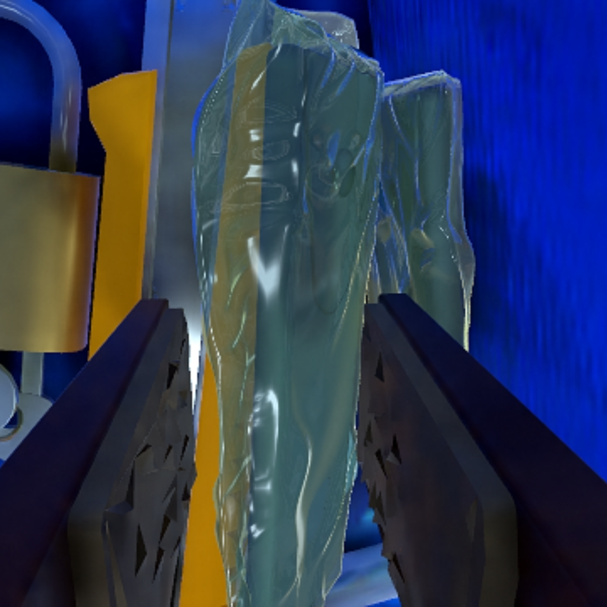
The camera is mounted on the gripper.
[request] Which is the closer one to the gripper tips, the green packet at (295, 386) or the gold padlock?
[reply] The green packet.
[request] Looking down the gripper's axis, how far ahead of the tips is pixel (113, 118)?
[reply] Approximately 2.3 centimeters.
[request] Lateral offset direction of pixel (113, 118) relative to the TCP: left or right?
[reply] Left.
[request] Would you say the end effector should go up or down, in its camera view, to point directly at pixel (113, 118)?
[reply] Up.
